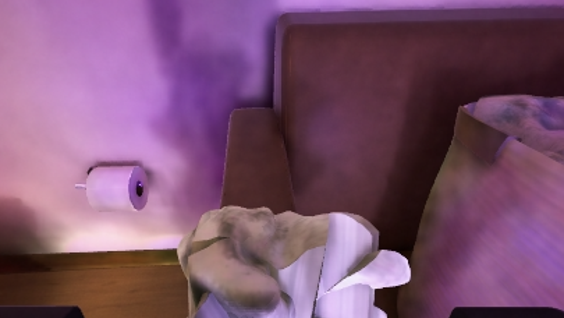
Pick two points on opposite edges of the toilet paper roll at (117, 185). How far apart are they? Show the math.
Physical size ≈ 11.2 cm
Edge pixels: (117, 165), (117, 210)
Apparent size = 210 - 165 = 45 px
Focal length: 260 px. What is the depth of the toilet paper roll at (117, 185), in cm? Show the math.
Distance = focal length * physical size / apparent size = 260 * 11.2 / 45 = 64.7 cm
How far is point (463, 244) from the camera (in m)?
0.298
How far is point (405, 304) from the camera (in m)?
0.406
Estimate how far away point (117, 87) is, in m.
0.566
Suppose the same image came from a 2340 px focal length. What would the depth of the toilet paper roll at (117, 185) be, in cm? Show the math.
Distance = focal length * physical size / apparent size = 2340 * 11.2 / 45 = 582.4 cm
